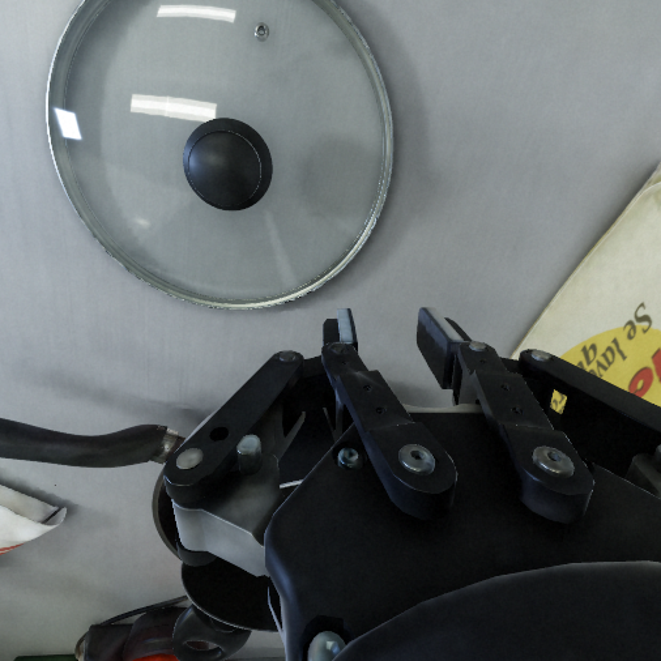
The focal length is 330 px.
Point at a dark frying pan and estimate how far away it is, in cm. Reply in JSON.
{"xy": [150, 444], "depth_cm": 29.8}
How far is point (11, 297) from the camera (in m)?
0.284
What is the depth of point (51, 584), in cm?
45.9
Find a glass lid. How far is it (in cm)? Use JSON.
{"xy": [244, 107], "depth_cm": 21.5}
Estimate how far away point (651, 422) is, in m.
0.082
